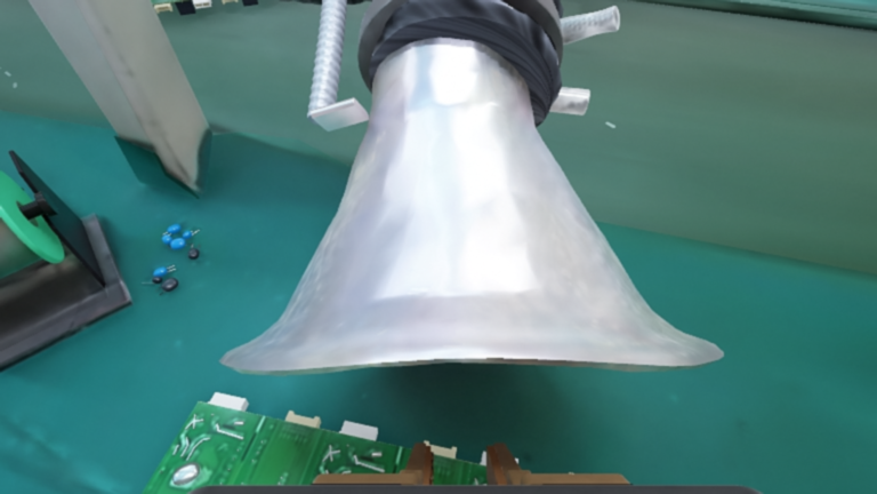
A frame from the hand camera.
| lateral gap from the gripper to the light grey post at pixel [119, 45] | 0.18 m left |
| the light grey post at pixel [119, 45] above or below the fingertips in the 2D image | above |
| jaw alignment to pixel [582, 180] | 0.11 m right, 0.15 m up |
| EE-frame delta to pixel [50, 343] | 0.23 m left, 0.03 m up, 0.09 m forward |
